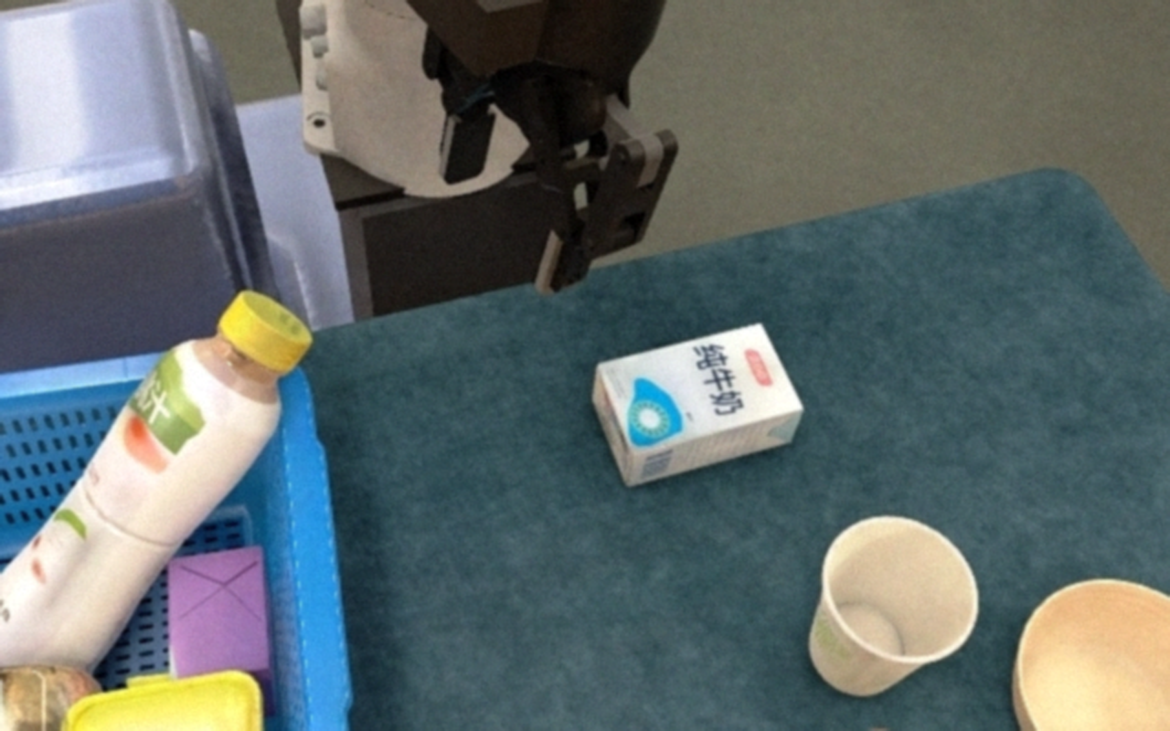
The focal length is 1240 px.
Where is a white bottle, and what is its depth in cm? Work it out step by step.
Location: (77, 605)
Endpoints: (84, 473), (180, 546)
Size in the image = √((180 - 84)² + (546 - 473)²) = 121 px
True size ≈ 5.8 cm
Depth = focal length · true size / size in the image = 1240 · 5.8 / 121 = 59.4 cm
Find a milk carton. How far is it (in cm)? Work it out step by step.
Location: (730, 393)
Endpoints: (603, 428), (787, 378)
Size in the image = √((787 - 603)² + (428 - 378)²) = 191 px
True size ≈ 11.3 cm
Depth = focal length · true size / size in the image = 1240 · 11.3 / 191 = 73.4 cm
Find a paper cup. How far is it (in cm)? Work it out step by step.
Location: (911, 594)
Endpoints: (810, 639), (963, 555)
Size in the image = √((963 - 810)² + (639 - 555)²) = 175 px
True size ≈ 9.5 cm
Depth = focal length · true size / size in the image = 1240 · 9.5 / 175 = 67.3 cm
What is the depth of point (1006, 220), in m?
0.870
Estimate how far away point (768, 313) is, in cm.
81.2
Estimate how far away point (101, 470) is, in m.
0.590
